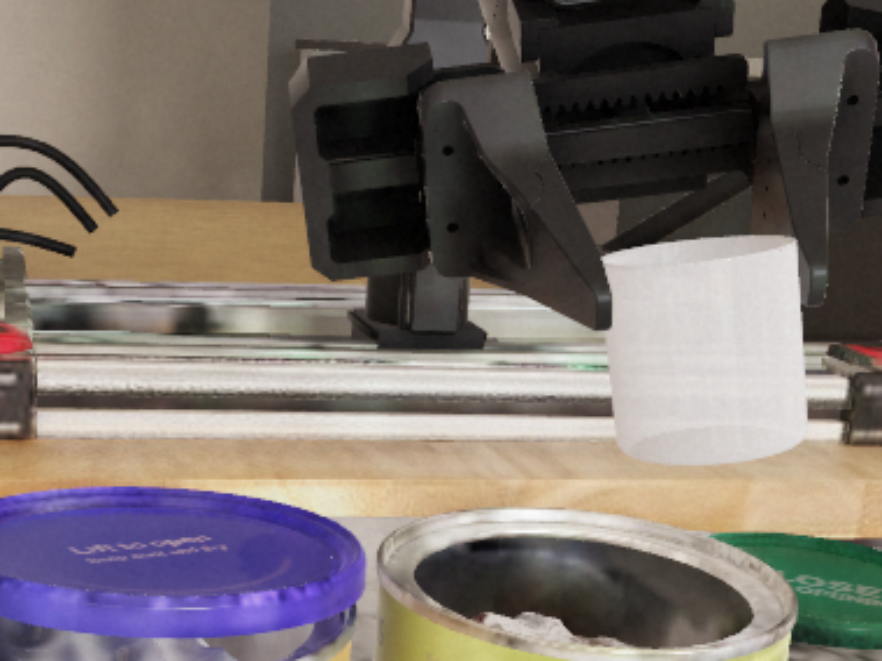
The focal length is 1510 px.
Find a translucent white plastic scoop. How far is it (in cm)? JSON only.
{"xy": [717, 385], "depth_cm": 34.4}
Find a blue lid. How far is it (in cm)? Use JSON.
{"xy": [229, 576], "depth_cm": 29.0}
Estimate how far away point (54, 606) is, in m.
0.263
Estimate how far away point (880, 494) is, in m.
0.742
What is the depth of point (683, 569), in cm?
34.4
